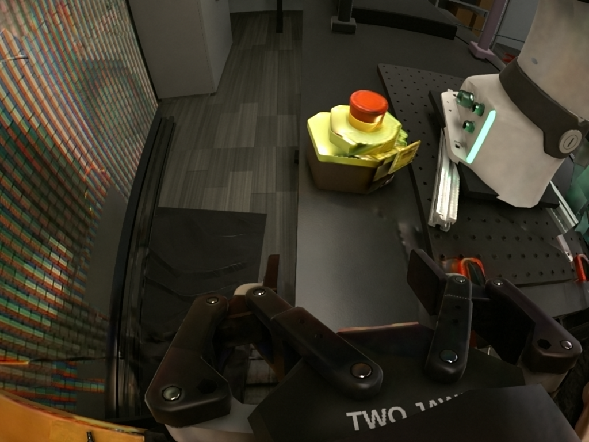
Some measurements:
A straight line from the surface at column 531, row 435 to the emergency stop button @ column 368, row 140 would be 29.0cm long.
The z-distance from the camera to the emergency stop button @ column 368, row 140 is 28.9cm.
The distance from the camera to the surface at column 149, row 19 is 136.3cm.
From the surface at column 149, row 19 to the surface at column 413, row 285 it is 199.6cm.
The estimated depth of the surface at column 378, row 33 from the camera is 64.0cm.
